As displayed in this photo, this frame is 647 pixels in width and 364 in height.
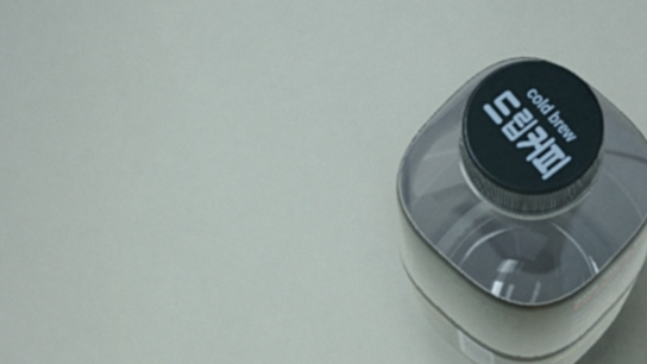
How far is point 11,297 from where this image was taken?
1057mm

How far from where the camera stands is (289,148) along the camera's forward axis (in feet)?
3.51

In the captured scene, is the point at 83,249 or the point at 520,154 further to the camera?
the point at 83,249

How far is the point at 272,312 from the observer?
1.05 metres

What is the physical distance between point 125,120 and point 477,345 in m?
0.15

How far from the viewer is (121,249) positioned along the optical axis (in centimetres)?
106.1

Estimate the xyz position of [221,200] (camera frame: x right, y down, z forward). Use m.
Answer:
(-0.033, 0.006, 1.064)

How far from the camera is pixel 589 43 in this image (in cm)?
107.6

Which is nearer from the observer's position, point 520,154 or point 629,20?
point 520,154

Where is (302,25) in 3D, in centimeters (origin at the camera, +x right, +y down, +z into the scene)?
(-0.7, -5.1, 108.2)

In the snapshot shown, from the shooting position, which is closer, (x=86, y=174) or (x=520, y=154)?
(x=520, y=154)

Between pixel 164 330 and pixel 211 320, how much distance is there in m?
0.01

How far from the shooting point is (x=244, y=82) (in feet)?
3.53

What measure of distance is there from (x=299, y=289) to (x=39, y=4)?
0.13m

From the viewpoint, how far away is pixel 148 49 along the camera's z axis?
3.546ft

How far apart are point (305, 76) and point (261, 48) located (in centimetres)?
1.8

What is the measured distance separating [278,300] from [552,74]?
185 millimetres

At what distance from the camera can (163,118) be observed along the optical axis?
107.3cm

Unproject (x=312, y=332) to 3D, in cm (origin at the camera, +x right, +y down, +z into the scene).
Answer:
(-0.4, 4.8, 105.0)

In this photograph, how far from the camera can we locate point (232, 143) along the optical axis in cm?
107.0

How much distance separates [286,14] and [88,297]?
0.376ft
